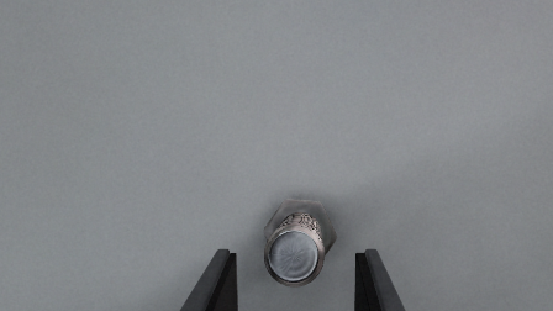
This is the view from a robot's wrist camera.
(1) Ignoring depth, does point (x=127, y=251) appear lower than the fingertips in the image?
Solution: No
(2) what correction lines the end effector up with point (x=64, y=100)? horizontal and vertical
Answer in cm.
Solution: Left: 12.1 cm, up: 5.7 cm
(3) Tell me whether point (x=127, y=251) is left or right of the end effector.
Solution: Left
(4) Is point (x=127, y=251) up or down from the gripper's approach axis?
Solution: Down
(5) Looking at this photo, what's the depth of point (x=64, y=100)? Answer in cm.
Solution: Around 19.5 cm
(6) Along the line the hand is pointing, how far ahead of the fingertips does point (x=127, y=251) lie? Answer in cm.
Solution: Around 5.4 cm
